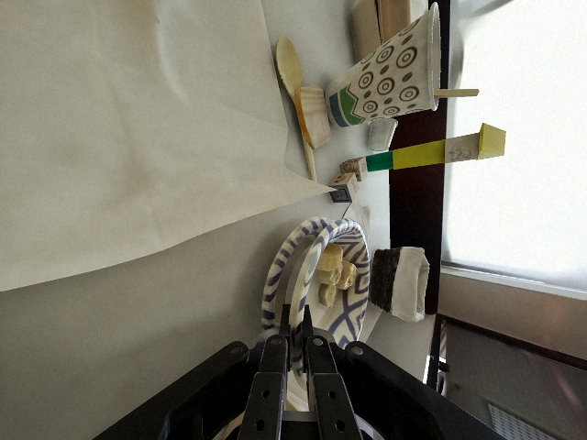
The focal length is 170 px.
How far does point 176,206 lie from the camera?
0.096 meters

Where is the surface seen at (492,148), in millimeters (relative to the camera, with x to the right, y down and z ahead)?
(224, -81, 195)

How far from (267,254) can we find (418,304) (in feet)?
1.548

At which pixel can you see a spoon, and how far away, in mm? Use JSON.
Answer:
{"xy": [287, 60], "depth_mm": 177}

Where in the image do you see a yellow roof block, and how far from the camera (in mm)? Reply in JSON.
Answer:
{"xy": [488, 149], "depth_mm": 192}

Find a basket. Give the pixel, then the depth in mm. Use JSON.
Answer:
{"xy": [390, 271], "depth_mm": 360}

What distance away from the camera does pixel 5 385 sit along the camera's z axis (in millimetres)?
73

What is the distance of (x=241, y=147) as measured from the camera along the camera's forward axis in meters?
0.146

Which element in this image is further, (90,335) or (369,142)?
(369,142)

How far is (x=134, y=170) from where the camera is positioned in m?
0.097

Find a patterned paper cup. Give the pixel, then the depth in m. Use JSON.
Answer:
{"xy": [363, 91], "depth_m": 0.196}

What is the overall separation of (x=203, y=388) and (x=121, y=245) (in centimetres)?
6.7

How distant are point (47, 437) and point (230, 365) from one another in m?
0.096

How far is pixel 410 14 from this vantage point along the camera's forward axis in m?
0.237

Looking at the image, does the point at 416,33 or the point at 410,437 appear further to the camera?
the point at 416,33

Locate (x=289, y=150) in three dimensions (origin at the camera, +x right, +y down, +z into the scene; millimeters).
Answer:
(-5, -76, 189)

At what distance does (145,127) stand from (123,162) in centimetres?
2.4

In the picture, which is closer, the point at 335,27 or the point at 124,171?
the point at 124,171

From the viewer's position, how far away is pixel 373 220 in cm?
39.3

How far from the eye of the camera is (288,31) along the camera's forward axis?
0.181 metres

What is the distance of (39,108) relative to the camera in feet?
0.248
